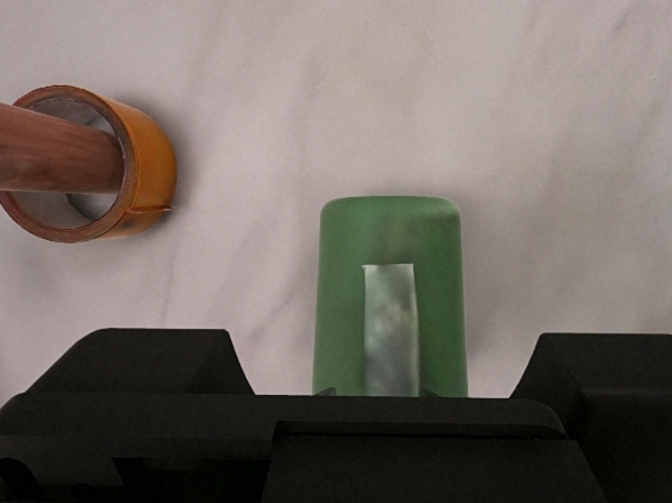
Prompt: State the lateral offset of the tape roll @ (131, 205) with respect to the gripper tips. Use a full sentence.
Response: To be in line with the tape roll @ (131, 205), the fingertips should slide 14.9 cm to the left.

Prompt: If the hand keeps moving straight where it points, how far until the fingertips are level with the tape roll @ (131, 205)? Use a full sentence.
Response: Counting only the direction the gripper points, the tape roll @ (131, 205) is ahead of the jaw tips by 10.0 cm.

Prompt: Point (239, 290), left or right of the fingertips, and how much? Use a full sentence.
Response: Relative to the jaws, the side-to-side position of point (239, 290) is 9.6 cm to the left.

Prompt: 24 cm forward along the gripper axis — would that still leave it short of point (239, 290)? (yes/no)
Response: No.

